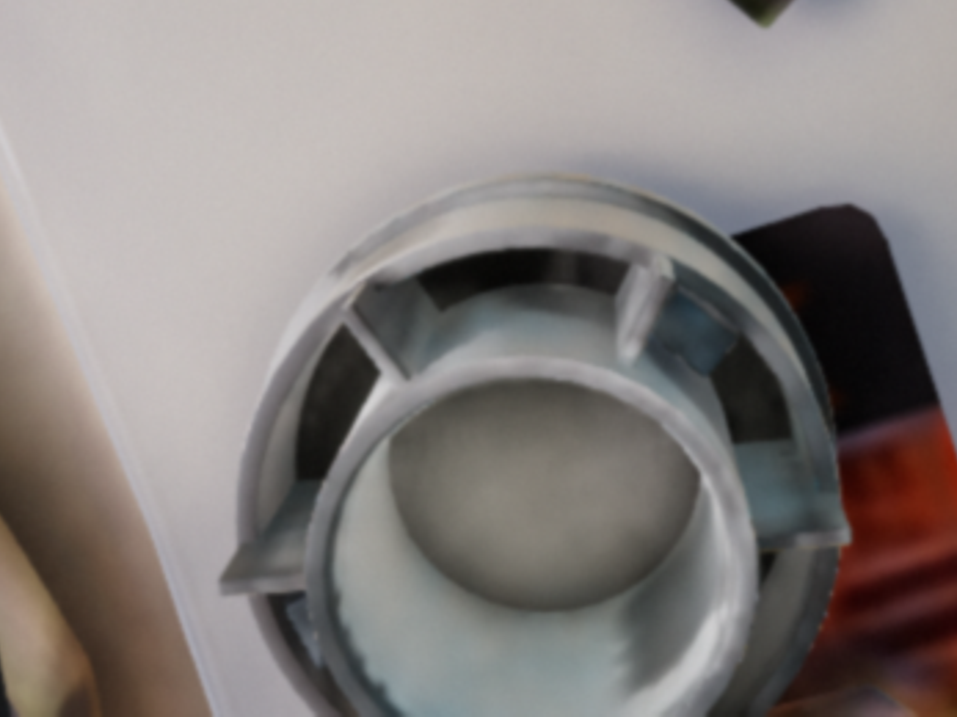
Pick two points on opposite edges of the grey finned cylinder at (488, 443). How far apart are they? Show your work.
True size: about 4.5 cm
Opposite edges: (246, 443), (835, 443)
Apparent size = 835 - 246 = 589 px
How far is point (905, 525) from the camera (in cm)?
15.1
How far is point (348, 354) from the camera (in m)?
0.146
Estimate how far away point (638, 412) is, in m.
0.148
